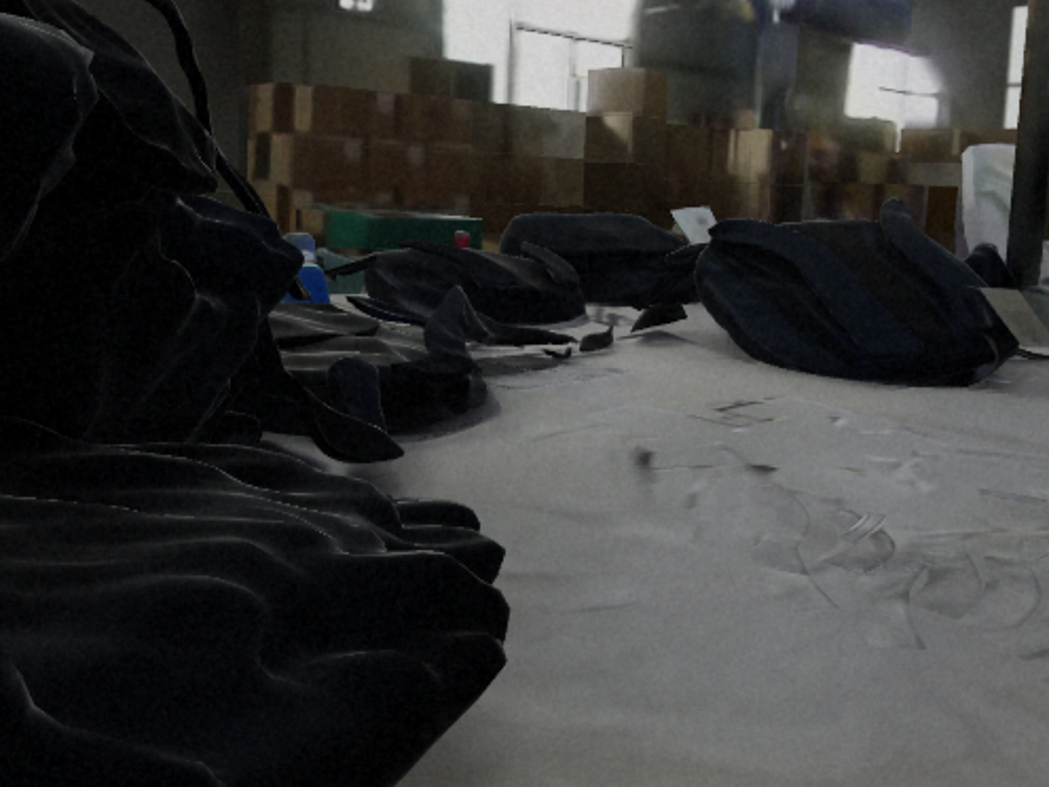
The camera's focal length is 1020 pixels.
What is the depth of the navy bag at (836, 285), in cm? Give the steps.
Physical size ≈ 45.7 cm
Opposite edges: (676, 268), (989, 303)
Size in pixels = √((989 − 676)² + (303 − 268)²) = 315 px
Distance = focal length × physical size ÷ size in pixels = 1020 × 45.7 ÷ 315 = 148.0 cm
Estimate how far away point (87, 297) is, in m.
0.402
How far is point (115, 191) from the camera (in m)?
0.439
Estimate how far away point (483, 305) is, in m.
1.574
